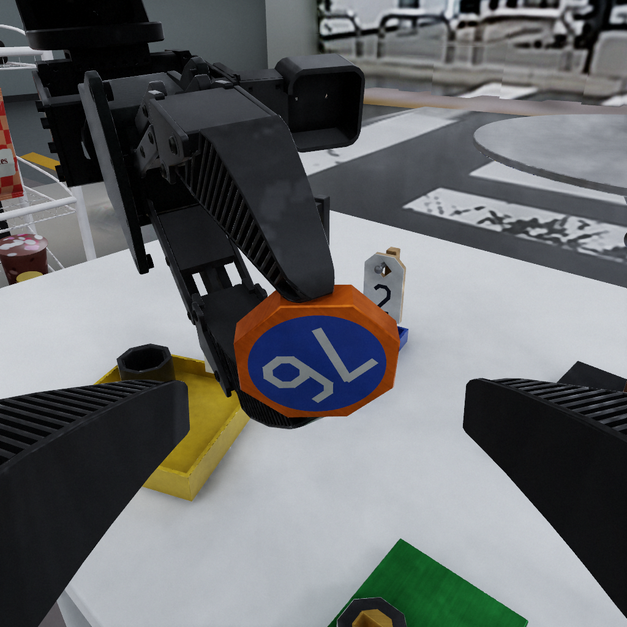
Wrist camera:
The real-world distance between point (4,163) and the large grey disc near (564,144) is approximately 1.25 meters.
Point (261,407) sits 0.18 meters from the camera.
As the crow flies, point (57,551) to the orange octagonal disc near (338,360) is 0.08 meters.
Of the large grey disc near (564,144) and the orange octagonal disc near (338,360), the one with the larger depth is the large grey disc.
Going straight from point (13,321) to point (408,458) covers 0.42 meters.
Out of point (57,551) and point (131,286), the one further from the camera is point (131,286).
